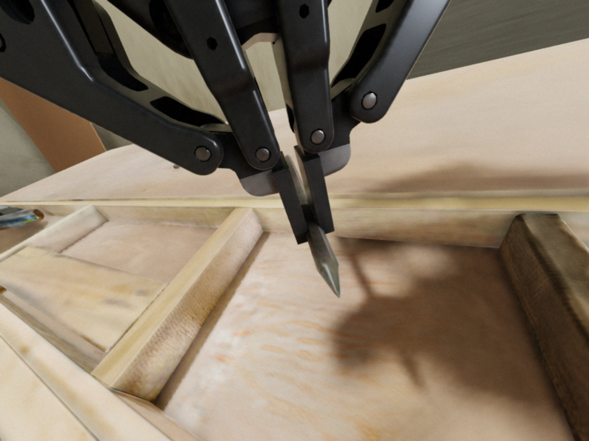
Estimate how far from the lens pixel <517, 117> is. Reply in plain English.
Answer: From the viewpoint of this photo, pixel <517, 117> is 210 mm away.
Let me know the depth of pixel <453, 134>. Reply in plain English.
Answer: The photo places pixel <453, 134> at a depth of 219 mm.
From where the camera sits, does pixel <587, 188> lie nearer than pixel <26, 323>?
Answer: yep
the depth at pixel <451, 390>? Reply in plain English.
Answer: Pixel <451, 390> lies at roughly 103 mm from the camera.
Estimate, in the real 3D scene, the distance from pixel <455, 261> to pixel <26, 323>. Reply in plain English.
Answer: Pixel <455, 261> and pixel <26, 323> are 346 mm apart.
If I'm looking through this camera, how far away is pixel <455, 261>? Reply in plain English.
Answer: The range from the camera to pixel <455, 261> is 154 mm.
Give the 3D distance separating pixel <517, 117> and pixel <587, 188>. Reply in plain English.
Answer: The real-world distance between pixel <517, 117> and pixel <587, 188> is approximately 133 mm.
